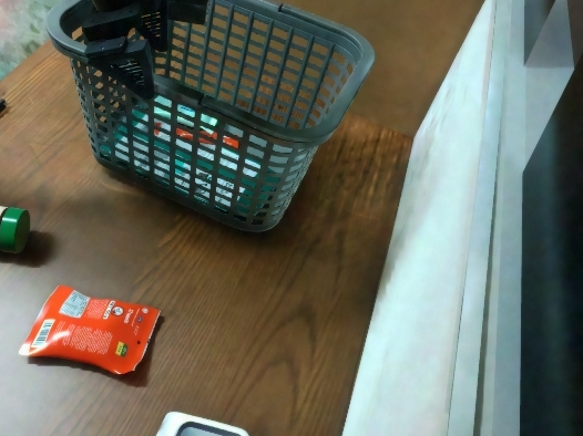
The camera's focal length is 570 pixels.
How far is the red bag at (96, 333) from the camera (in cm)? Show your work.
True size ≈ 15.5 cm
Edge pixels: (36, 318), (147, 346)
Apparent size = sqrt((147 - 36)^2 + (346 - 318)^2) = 114 px
Distance = focal length * true size / apparent size = 570 * 15.5 / 114 = 77.5 cm
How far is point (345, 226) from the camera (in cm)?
101.8
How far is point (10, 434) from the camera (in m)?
0.694
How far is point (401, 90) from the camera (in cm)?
115.9
